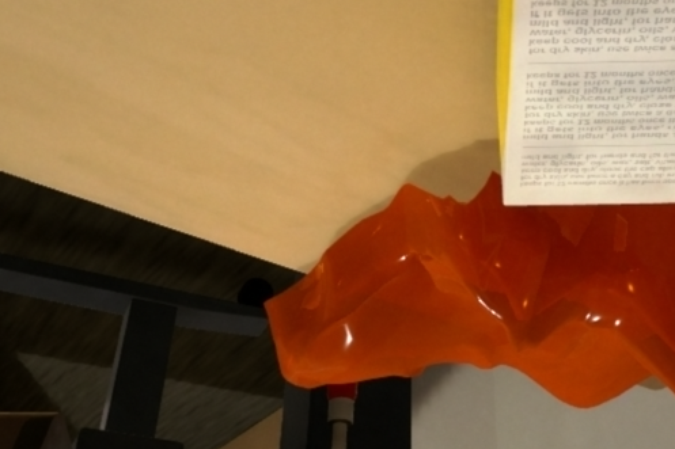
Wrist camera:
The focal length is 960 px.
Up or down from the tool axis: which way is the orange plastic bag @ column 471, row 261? down
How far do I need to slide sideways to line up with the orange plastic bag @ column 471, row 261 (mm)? 9 mm to the right
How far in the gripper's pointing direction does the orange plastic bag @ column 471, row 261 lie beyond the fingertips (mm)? about 98 mm
